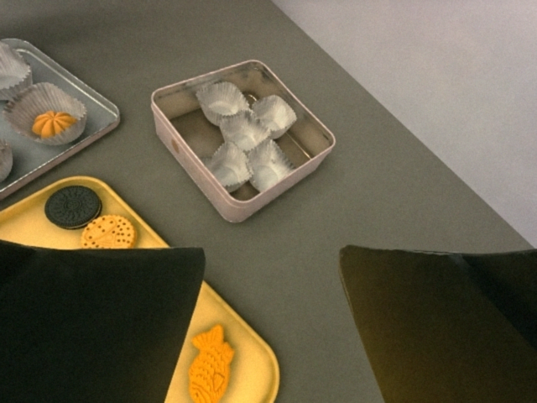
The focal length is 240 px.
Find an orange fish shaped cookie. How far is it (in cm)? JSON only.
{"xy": [203, 369], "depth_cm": 21.3}
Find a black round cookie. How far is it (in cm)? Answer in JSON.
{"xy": [62, 211], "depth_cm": 24.0}
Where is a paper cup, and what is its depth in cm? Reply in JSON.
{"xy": [58, 99], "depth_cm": 28.7}
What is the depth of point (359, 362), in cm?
27.0
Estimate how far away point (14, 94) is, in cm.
27.9
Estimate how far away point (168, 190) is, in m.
0.296
